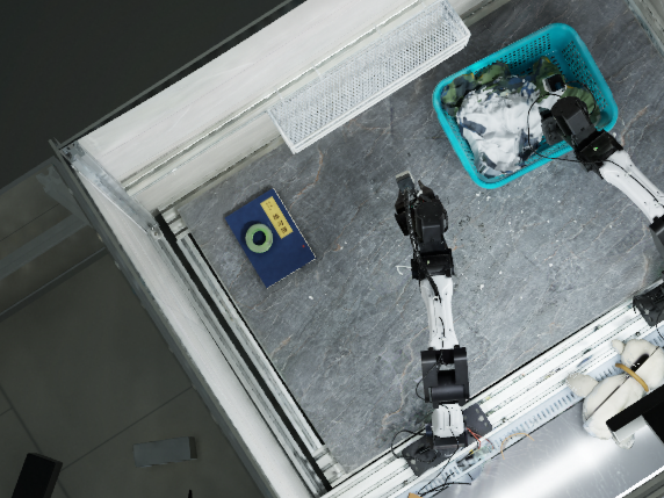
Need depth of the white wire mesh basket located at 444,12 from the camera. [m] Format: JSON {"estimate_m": 3.81}
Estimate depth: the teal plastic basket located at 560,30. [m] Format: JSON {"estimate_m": 4.09}
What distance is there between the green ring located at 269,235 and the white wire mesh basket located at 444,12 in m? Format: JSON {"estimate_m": 0.66}
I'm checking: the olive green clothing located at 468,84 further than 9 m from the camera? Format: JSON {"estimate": false}
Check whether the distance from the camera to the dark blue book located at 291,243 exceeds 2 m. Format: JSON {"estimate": true}
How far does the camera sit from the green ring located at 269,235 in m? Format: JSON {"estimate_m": 4.13}
